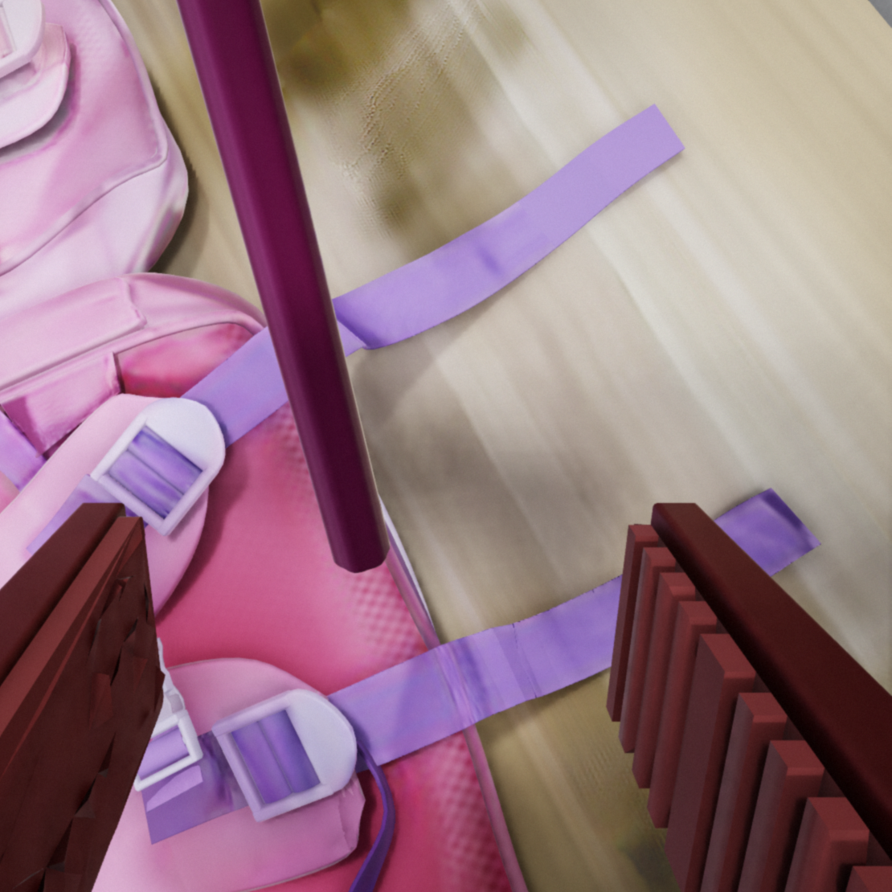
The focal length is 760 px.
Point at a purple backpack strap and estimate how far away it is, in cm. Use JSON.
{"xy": [390, 729], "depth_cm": 23.3}
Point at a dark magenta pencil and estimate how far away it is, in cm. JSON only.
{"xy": [280, 199], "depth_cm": 8.3}
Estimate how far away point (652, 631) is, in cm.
6.2
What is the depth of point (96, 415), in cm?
25.0
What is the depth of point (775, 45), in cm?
33.1
